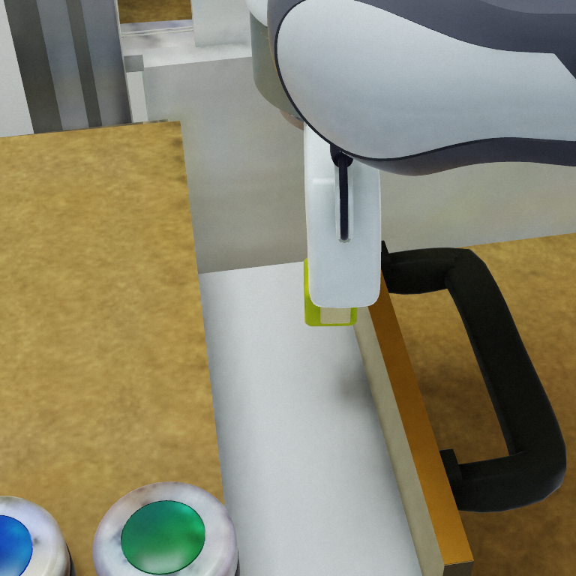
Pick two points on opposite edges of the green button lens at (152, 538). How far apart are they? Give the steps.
True span: about 3.9 cm
Edges: (122, 538), (204, 538)
Apparent span = 204 - 122 = 82 px
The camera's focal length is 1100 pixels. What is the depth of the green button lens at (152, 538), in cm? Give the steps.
Distance = focal length * true span / apparent span = 1100 * 3.9 / 82 = 52.3 cm
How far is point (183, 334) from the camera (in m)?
0.665
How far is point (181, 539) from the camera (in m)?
0.522
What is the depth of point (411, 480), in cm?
67.1
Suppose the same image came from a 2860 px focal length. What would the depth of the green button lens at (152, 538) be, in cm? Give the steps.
Distance = focal length * true span / apparent span = 2860 * 3.9 / 82 = 136.0 cm
